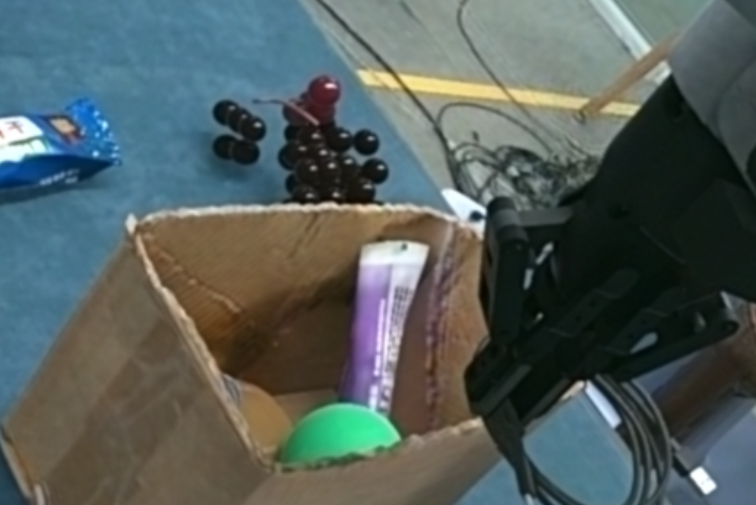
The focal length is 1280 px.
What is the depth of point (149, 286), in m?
0.540
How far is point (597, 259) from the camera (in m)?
0.498
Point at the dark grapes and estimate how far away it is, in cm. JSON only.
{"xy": [303, 155], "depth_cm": 87.2}
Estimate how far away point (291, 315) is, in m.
0.705
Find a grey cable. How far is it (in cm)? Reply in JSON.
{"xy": [524, 470], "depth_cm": 53.0}
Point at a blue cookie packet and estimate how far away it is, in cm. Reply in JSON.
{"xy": [19, 147], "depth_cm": 72.9}
